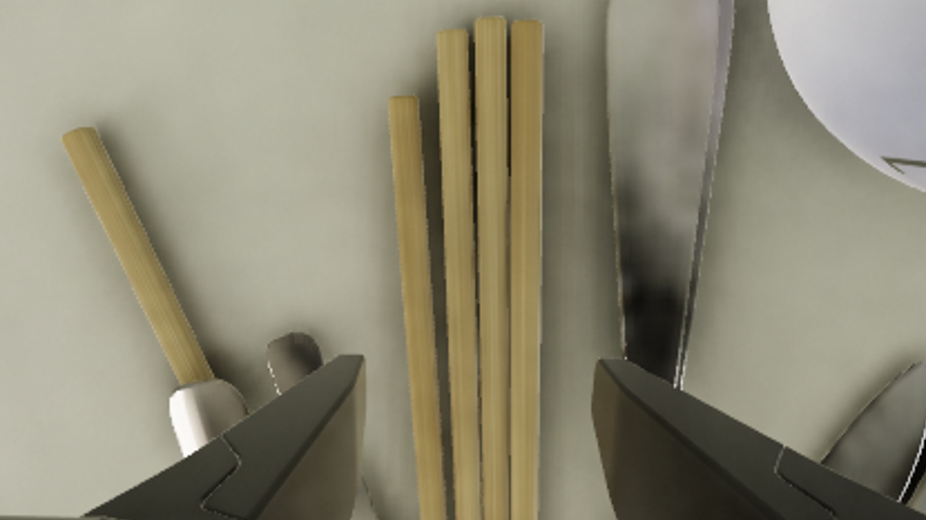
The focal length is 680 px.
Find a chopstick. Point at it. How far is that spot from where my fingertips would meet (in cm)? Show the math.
Where the fingertips would meet: pixel (479, 389), depth ≈ 11.1 cm
Chopstick: pixel (155, 280), depth ≈ 13.9 cm
Forward = object depth − fingertip depth = 13.9 − 11.1 = 2.8 cm
Right of the fingertips ≈ -6.3 cm
Down from the fingertips ≈ -1.6 cm
Straight-line distance = √(forward² + right² + down²) = √(2.8² + (-6.3)² + (-1.6)²) = 7.1 cm
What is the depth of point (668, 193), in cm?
12.7
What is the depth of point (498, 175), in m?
0.13
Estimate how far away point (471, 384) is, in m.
0.14
